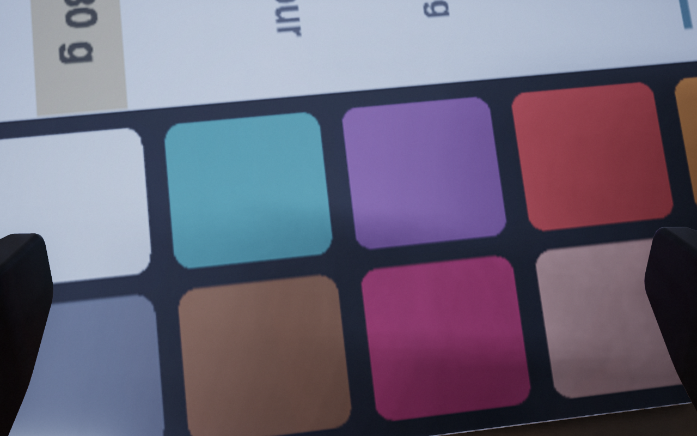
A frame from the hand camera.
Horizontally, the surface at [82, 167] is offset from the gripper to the left.
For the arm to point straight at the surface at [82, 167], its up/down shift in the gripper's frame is 0.018m down.
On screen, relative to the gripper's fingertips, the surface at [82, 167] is higher.
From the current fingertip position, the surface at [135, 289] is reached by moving 0.049m to the left, 0.042m down and 0.062m forward.
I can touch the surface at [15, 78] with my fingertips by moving 0.079m to the left, 0.001m up and 0.092m forward.
